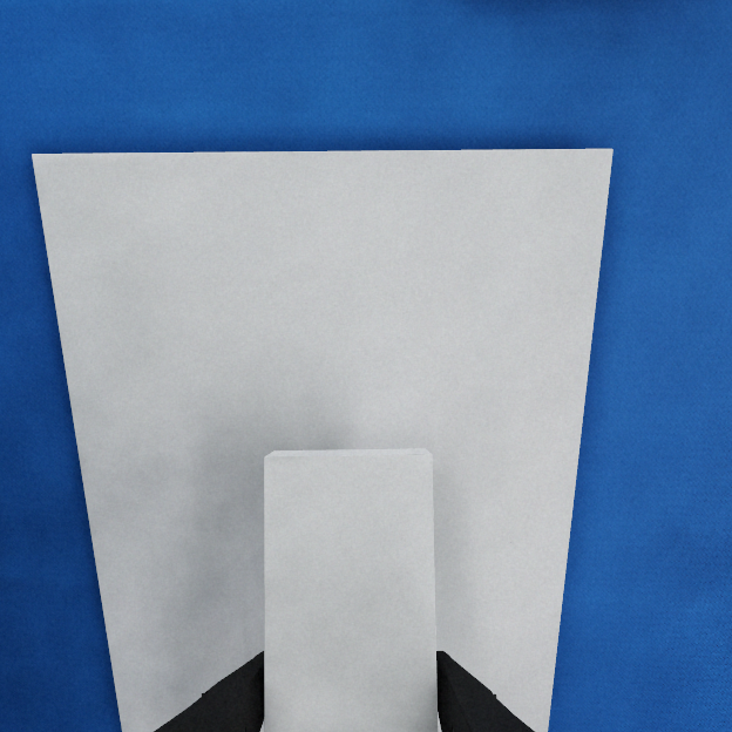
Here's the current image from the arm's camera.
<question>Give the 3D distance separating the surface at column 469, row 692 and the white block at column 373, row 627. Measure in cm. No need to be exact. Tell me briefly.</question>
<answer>Around 3 cm, point to point.</answer>
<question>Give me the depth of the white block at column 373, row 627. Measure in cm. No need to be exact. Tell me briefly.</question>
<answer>That's 15 cm.</answer>
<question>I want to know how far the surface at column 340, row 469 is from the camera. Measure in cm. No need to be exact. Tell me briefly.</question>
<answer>Depth: 16 cm.</answer>
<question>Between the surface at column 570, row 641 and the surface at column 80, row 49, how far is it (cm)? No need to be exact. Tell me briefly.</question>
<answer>35 cm or so.</answer>
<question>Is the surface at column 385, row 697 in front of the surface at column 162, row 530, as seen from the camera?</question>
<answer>yes</answer>
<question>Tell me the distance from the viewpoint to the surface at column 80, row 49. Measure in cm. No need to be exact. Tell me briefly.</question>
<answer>That's 19 cm.</answer>
